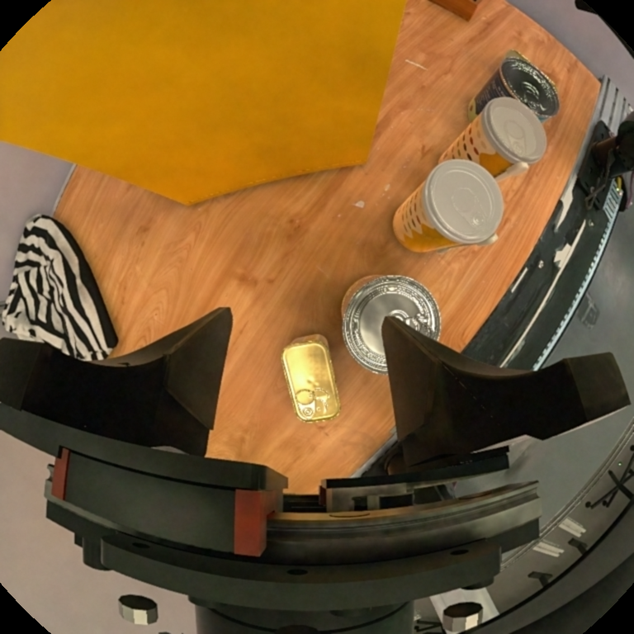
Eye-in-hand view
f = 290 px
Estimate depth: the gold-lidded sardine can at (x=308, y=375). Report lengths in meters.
Its depth is about 0.313 m.
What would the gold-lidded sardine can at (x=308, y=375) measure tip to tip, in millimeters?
I'd put the gold-lidded sardine can at (x=308, y=375) at 103 mm.
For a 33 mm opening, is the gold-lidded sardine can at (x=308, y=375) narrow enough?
No
